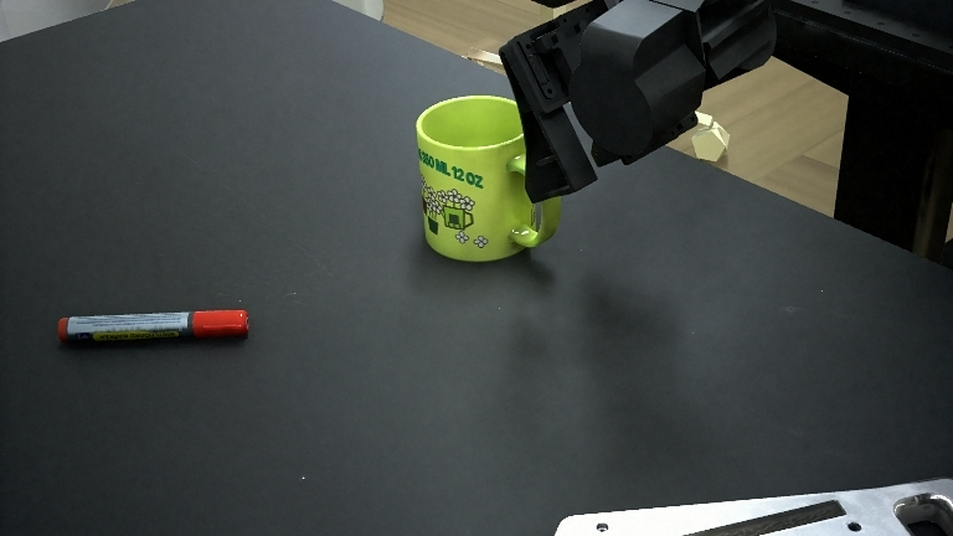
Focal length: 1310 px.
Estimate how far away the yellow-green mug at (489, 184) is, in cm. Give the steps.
Physical size ≈ 12.5 cm
Endpoints: (482, 95), (496, 260)
Apparent size = √((496 − 482)² + (260 − 95)²) = 166 px
Distance from the camera = focal length × physical size ÷ apparent size = 1310 × 12.5 ÷ 166 = 98.6 cm
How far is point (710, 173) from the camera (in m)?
1.065
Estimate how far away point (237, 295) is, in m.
0.945
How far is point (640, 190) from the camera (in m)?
1.047
